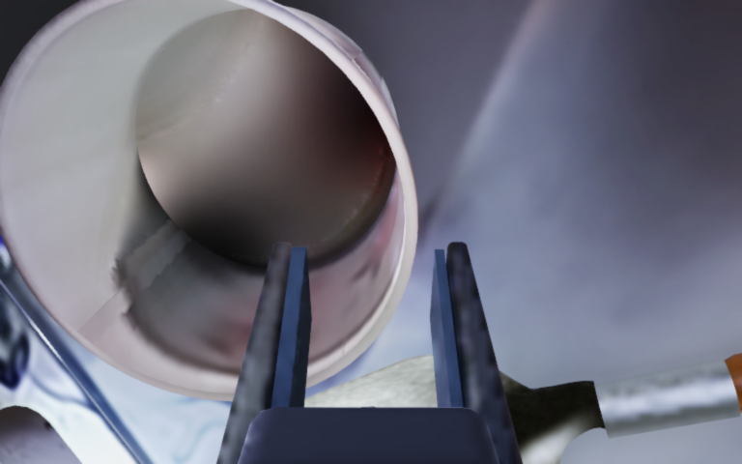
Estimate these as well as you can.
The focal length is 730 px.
Still short of the spot at x=149, y=334 after the jaws advance 2 cm straight ahead? (yes/no)
yes
How far am I from the spot at x=357, y=404, measured at the fingertips? Tell me briefly.
The fingertips are 9.3 cm from the spot at x=357, y=404.
need to line the fingers up with the spot at x=149, y=334, which way, left or right? Tell me briefly.
I'd say left.
Is the spot at x=195, y=276 to your left, gripper-wise? (yes/no)
yes
would 4 cm of forward travel leave the gripper short of the spot at x=195, y=276
(yes/no)
yes
